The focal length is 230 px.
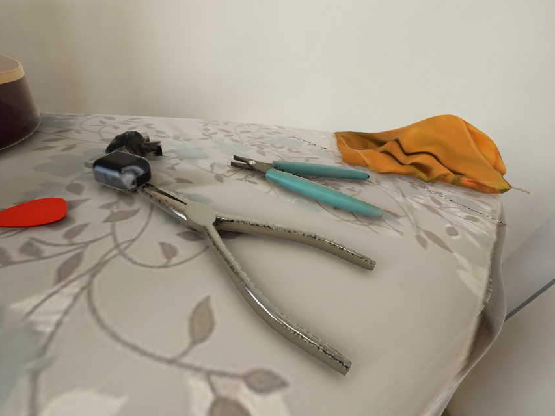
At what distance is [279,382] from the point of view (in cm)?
7.3

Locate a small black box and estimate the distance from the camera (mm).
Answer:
(129, 171), 135 mm

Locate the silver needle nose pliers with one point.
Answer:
(317,349)

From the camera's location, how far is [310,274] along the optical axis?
0.114 meters

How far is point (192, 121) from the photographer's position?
30.3 centimetres

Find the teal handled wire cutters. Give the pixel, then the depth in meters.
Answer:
(311, 188), 0.174 meters

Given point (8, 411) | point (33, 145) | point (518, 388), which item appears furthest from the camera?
point (518, 388)

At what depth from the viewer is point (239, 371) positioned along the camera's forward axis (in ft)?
0.241

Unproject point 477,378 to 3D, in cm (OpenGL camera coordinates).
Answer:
(63.8, -55.2, -79.4)

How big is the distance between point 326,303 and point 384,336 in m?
0.024

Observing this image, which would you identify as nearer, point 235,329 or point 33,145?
point 235,329

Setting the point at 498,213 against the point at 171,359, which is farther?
the point at 498,213

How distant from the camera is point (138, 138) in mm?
176

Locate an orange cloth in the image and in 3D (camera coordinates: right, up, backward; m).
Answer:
(480,164), at (0.216, 0.047, -0.265)

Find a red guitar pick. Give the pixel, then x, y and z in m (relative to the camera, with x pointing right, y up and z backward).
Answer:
(41,217), at (-0.118, -0.005, -0.108)

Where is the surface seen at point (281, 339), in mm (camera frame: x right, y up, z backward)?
(1, -48, -85)

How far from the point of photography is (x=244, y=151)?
9.55 inches

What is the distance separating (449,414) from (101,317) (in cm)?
124.0

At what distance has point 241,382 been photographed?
0.233ft

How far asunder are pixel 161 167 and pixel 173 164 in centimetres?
1.1

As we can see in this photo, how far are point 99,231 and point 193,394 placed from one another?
9.0 cm

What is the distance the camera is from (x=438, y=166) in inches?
9.99
